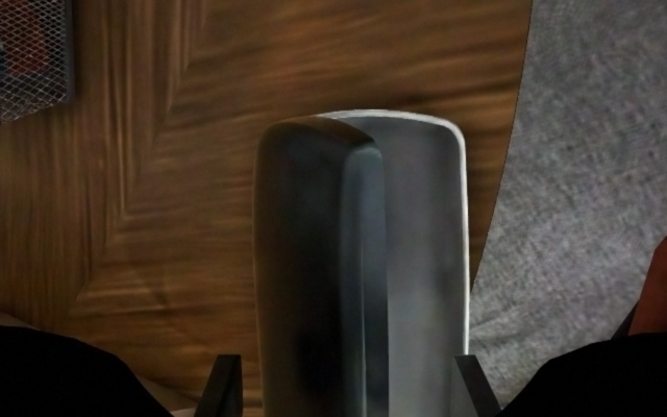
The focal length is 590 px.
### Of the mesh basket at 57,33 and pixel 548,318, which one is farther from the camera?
pixel 548,318

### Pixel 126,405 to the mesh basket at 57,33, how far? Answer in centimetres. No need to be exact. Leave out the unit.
26

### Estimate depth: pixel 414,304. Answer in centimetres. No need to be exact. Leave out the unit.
22

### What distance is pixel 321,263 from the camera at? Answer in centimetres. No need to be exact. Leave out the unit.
15

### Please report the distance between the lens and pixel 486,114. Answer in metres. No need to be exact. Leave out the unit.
0.19

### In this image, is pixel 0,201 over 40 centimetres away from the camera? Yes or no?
no

